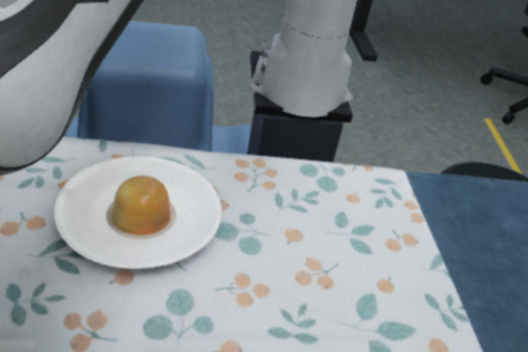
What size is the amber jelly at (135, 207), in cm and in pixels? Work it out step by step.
Physical size ≈ 8.2 cm
Edge pixels: (108, 207), (173, 207)
Apparent size = 173 − 108 = 65 px
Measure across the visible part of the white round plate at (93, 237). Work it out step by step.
Physical size ≈ 20.2 cm
Edge pixels: (54, 212), (221, 212)
Apparent size = 221 − 54 = 167 px
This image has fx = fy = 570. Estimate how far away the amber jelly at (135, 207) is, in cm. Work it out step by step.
Depth = focal length × physical size ÷ apparent size = 570 × 8.2 ÷ 65 = 71.9 cm
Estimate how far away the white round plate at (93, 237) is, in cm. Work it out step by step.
Depth = focal length × physical size ÷ apparent size = 570 × 20.2 ÷ 167 = 68.9 cm
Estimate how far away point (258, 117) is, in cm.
104.4
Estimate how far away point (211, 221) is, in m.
0.729
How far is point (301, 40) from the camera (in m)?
0.917
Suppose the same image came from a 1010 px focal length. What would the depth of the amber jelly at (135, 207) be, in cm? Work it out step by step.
Depth = focal length × physical size ÷ apparent size = 1010 × 8.2 ÷ 65 = 127.4 cm
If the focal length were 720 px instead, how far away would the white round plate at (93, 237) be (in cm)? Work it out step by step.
Depth = focal length × physical size ÷ apparent size = 720 × 20.2 ÷ 167 = 87.1 cm
